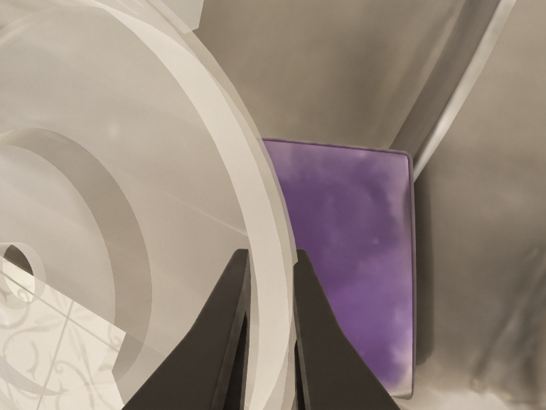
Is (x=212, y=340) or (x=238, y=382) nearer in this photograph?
(x=212, y=340)

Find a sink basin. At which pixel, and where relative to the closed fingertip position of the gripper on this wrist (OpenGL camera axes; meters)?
(443, 92), offset (0.094, 0.077, -0.134)

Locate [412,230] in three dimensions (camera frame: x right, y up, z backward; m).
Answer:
(0.063, -0.012, -0.209)

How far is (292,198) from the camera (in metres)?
0.224

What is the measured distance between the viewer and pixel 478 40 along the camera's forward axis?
214 mm

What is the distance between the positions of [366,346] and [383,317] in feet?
0.057

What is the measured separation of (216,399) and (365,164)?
0.500 feet

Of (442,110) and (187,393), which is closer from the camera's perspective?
(187,393)

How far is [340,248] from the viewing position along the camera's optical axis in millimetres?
219

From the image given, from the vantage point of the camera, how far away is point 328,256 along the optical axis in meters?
0.222

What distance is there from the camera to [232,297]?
96 mm

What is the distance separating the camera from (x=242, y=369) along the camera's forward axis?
10.8cm

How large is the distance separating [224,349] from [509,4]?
0.641 ft

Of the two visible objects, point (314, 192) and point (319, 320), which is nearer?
point (319, 320)

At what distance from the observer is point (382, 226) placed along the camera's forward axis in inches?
8.30

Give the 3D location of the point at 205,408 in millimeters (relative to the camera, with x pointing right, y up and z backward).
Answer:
(-10, -30, -69)

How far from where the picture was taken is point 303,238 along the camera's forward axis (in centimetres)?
22.5
